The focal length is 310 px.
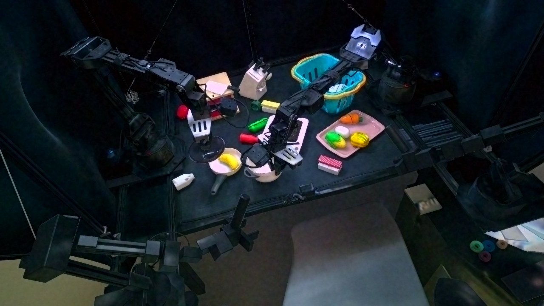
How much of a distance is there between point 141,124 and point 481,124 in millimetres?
1151

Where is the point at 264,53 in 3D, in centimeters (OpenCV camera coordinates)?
(-3.6, -46.2, 145.3)

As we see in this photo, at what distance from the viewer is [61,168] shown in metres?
0.777

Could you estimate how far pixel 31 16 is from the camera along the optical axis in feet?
2.769

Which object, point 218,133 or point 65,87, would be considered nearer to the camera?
point 65,87

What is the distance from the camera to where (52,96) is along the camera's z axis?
97.7 centimetres

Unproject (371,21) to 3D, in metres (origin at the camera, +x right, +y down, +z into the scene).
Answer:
(0.466, -0.618, 1.471)

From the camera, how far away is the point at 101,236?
0.862 m

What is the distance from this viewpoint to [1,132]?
593mm

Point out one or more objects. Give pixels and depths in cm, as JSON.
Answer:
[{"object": "small pale box", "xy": [430, 202], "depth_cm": 116.6}, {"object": "cleaver knife", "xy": [213, 88], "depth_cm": 123.5}, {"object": "striped block", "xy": [334, 163], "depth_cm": 102.5}]

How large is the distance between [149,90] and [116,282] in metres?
0.996

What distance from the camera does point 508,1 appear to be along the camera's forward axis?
2.706 feet

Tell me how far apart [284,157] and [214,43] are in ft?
2.456

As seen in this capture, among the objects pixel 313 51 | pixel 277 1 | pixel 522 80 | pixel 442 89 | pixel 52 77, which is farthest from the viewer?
pixel 313 51

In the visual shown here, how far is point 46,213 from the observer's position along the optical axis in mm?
713

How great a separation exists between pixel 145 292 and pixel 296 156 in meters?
0.498

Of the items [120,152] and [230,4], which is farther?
[230,4]

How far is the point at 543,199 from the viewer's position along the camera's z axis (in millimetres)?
864
